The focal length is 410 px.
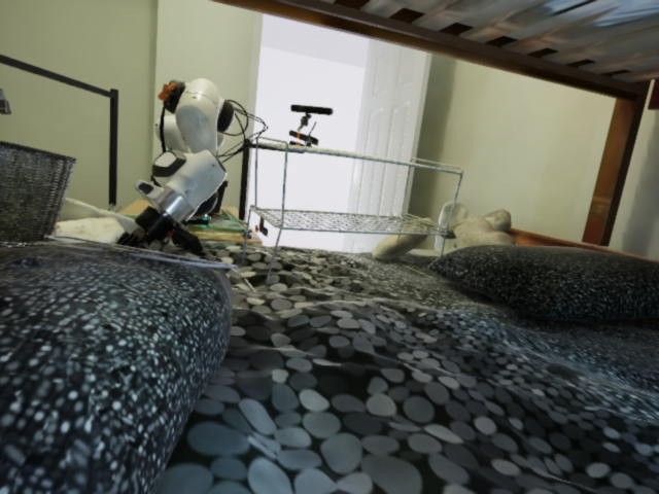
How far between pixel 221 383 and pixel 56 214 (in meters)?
0.606

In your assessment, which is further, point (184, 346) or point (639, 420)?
point (639, 420)

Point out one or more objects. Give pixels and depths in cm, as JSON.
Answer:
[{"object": "dark speckled pillow", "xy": [588, 272], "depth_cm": 95.6}, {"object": "white clothes hanger", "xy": [174, 255], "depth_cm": 67.5}, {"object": "wire shelf", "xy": [318, 151], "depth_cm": 95.9}]

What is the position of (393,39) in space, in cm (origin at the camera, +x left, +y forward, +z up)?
(-16.1, 101.9, 51.9)

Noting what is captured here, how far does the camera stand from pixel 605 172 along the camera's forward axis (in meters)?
1.399

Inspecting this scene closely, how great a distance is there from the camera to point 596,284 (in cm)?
92.2

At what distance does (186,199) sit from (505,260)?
0.799 metres

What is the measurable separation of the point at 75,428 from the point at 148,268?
31.1 centimetres

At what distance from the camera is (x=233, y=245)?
4.401 feet

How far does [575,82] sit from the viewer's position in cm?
122.2

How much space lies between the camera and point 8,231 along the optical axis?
30.00 inches

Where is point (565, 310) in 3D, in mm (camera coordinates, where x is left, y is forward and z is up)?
(-508, 876, -136)

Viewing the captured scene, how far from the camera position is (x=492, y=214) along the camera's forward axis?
154.9 cm

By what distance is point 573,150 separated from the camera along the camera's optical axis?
5.592 feet

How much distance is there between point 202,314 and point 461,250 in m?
0.911

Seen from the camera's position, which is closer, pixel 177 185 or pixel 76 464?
pixel 76 464

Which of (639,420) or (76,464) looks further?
(639,420)

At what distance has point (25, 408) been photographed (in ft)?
0.882
